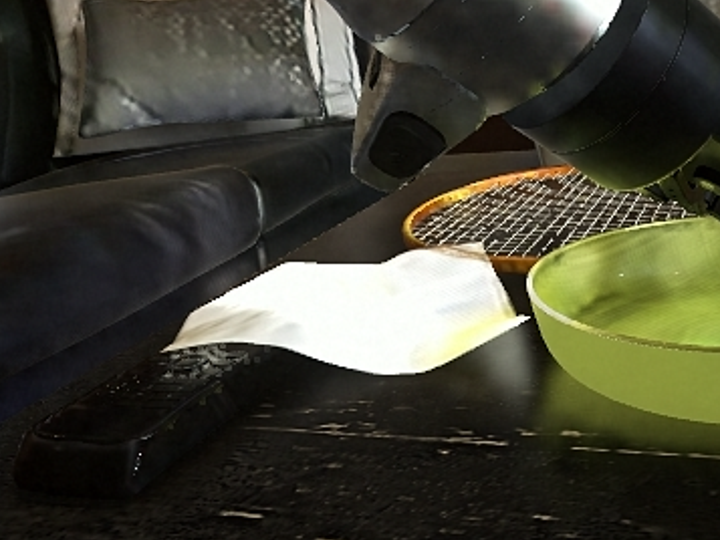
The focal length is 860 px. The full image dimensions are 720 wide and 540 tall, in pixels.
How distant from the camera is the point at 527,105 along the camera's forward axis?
298mm

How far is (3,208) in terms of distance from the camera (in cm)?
116.8

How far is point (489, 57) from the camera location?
0.26 m

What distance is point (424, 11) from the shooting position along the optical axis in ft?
0.82

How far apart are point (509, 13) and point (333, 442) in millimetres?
176

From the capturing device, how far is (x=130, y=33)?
1.53 m

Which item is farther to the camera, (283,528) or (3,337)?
(3,337)

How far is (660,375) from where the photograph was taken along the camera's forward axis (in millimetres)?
290

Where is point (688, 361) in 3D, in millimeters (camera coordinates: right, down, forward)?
(110, 31, 280)

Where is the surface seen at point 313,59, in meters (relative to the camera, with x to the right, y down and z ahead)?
(-0.088, -0.417, 1.718)

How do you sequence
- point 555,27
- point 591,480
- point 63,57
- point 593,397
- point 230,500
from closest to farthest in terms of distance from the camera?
point 555,27, point 591,480, point 230,500, point 593,397, point 63,57

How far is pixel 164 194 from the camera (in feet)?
3.92

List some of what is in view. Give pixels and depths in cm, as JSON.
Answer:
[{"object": "white rumpled sheet", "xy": [448, 283], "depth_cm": 48.6}, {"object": "black remote", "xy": [146, 410], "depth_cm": 34.7}]

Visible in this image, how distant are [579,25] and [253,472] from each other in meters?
0.19

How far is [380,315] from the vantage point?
0.45 m

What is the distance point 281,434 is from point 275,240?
110.2cm

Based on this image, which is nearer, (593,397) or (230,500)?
(230,500)

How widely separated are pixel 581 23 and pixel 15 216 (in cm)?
97.4
